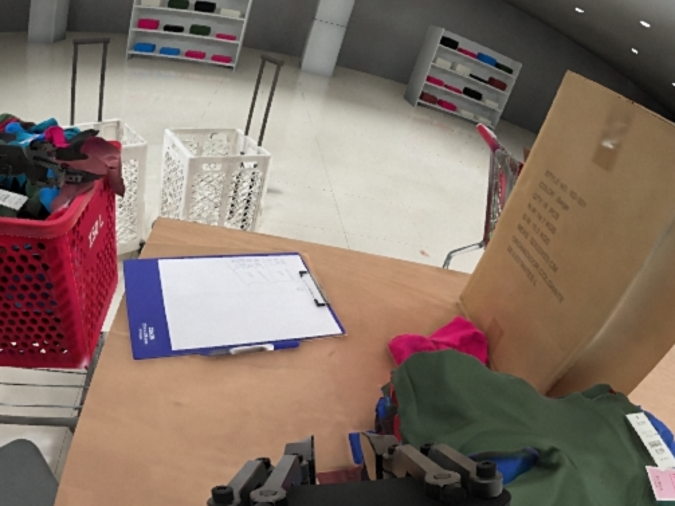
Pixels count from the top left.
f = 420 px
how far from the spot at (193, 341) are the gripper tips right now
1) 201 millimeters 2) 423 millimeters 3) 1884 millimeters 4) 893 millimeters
2
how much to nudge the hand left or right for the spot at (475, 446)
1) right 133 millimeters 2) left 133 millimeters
1
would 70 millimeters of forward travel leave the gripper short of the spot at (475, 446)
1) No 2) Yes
2
